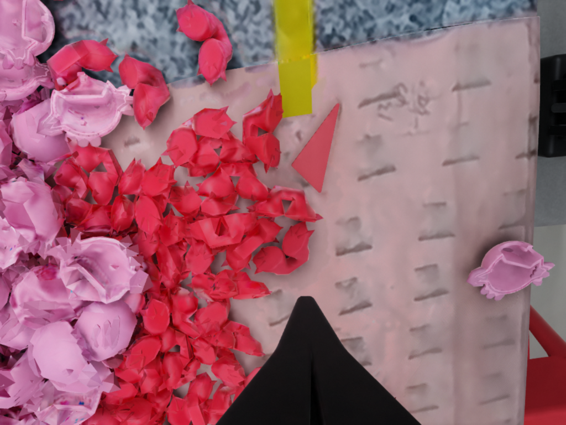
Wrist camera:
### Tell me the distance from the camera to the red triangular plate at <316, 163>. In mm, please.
176mm

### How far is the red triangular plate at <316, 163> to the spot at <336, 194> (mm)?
19mm

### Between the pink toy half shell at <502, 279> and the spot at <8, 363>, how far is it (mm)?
239mm

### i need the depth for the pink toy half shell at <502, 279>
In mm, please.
187mm

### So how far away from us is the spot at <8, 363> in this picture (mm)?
170mm

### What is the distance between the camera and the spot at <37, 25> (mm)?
163mm

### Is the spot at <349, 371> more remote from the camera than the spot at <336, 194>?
no

